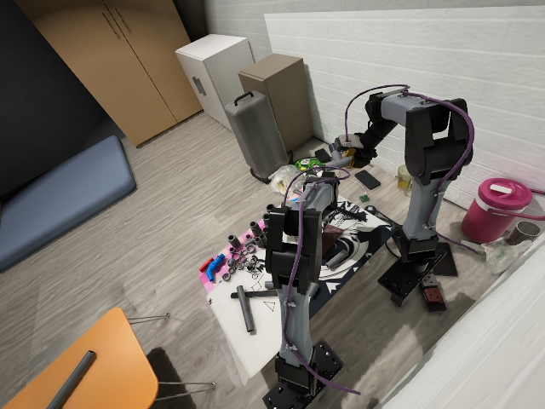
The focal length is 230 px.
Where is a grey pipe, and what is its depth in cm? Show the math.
Position in the image: (242, 293)
Opposite edges: (239, 285), (251, 331)
Size in the image = √((251 − 239)² + (331 − 285)²) = 48 px
True size ≈ 14.2 cm
Distance from the camera = focal length × true size / size in the image = 230 × 14.2 / 48 = 68.0 cm
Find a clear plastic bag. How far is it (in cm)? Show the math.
Position in the image: (501, 256)
Opposite edges: (486, 260), (532, 245)
Size in the image = √((532 − 486)² + (260 − 245)²) = 48 px
True size ≈ 16.0 cm
Distance from the camera = focal length × true size / size in the image = 230 × 16.0 / 48 = 76.7 cm
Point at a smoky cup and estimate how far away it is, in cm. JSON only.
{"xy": [528, 229], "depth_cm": 87.5}
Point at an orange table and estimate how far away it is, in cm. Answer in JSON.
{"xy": [135, 388], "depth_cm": 70.4}
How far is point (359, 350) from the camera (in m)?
0.838
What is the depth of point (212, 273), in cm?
84.1
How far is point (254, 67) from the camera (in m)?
1.430
